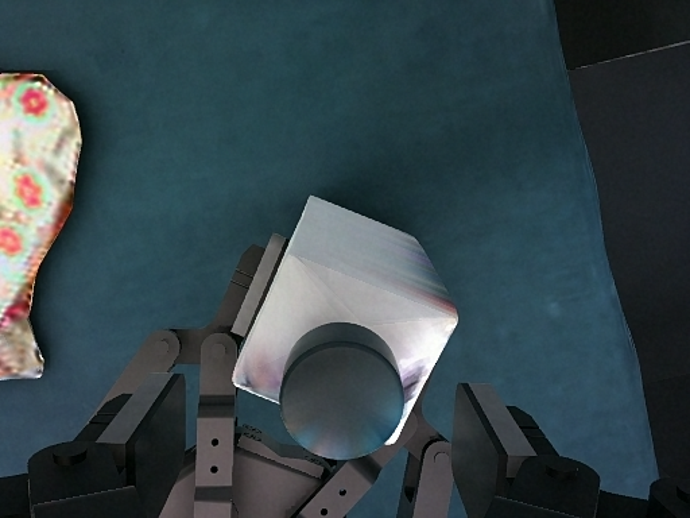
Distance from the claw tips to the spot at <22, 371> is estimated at 27 centimeters.
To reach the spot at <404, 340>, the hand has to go right.
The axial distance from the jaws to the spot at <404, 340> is 5 centimeters.
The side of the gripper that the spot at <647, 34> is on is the right.
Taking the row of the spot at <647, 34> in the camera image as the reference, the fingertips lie below it.
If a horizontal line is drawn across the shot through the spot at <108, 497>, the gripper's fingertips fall above it.
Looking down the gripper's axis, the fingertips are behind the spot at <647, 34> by 34 centimeters.
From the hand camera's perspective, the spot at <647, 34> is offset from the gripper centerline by 13 centimeters up.
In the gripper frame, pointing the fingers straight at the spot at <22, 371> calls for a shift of 16 centimeters left and 6 centimeters down.
